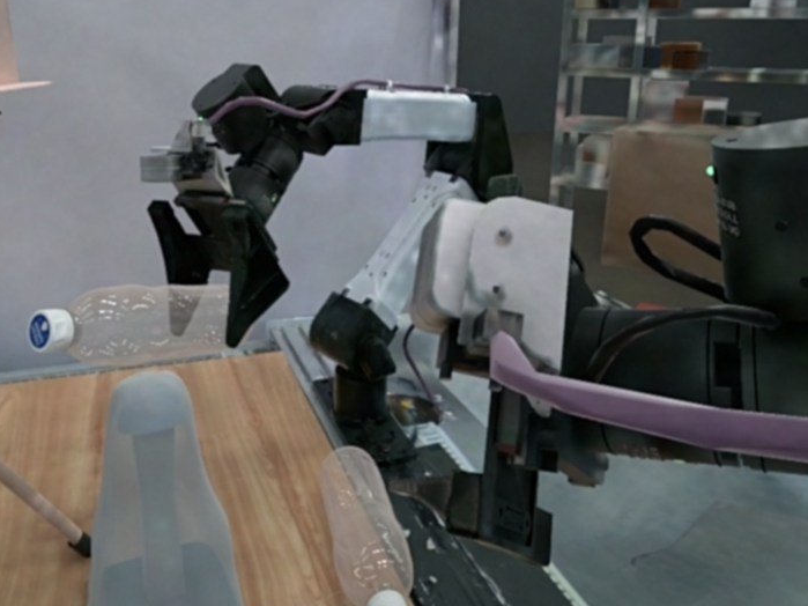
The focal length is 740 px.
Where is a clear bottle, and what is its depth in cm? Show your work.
Location: (195, 326)
Endpoints: (141, 285), (145, 361)
Apparent span = √((145 − 141)² + (361 − 285)²) = 76 px
True span ≈ 6.0 cm
Distance = focal length × true span ÷ apparent span = 740 × 6.0 ÷ 76 = 58.4 cm
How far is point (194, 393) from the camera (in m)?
0.964
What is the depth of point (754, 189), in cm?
23.5
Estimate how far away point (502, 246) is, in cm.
23.9
